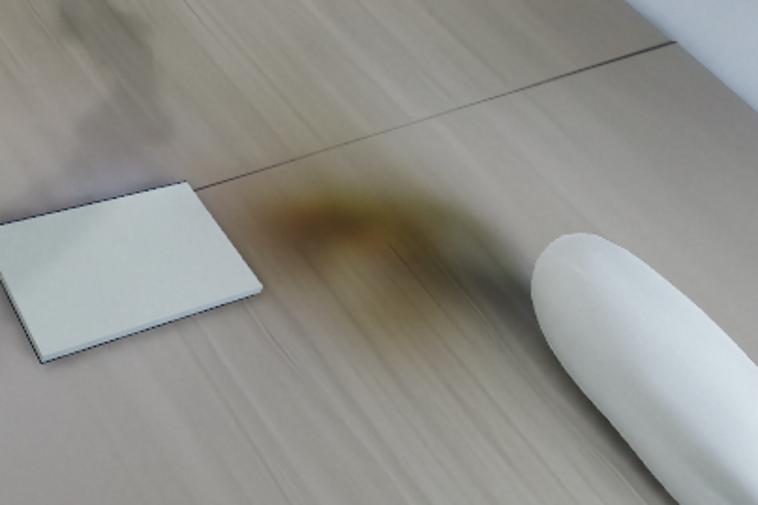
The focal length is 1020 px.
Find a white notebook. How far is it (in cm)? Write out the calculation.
Position in the image: (59, 297)
Opposite edges: (7, 297), (219, 229)
Apparent size = √((219 - 7)² + (297 - 229)²) = 223 px
Physical size ≈ 21.3 cm
Distance = focal length × physical size / apparent size = 1020 × 21.3 / 223 = 97.4 cm
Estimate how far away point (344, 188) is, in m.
1.140
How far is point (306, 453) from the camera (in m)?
0.885
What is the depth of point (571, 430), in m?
0.998
